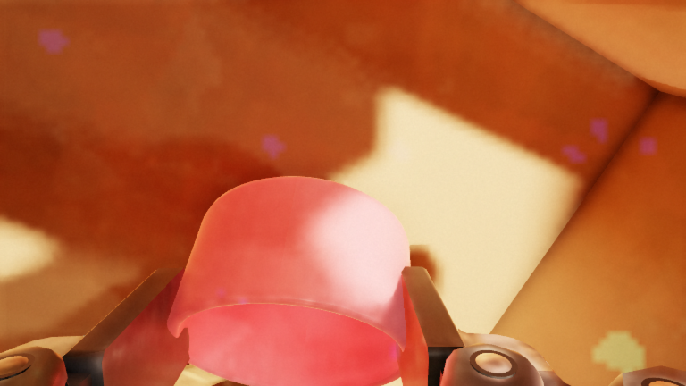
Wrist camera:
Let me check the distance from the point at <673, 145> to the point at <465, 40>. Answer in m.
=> 0.070 m
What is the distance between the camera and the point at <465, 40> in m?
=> 0.125 m
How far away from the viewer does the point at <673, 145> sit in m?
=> 0.133 m
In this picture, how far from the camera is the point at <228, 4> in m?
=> 0.111 m
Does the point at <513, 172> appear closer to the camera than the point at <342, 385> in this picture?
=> nope
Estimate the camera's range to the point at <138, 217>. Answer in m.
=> 0.129 m
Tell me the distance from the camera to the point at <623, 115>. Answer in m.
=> 0.144 m
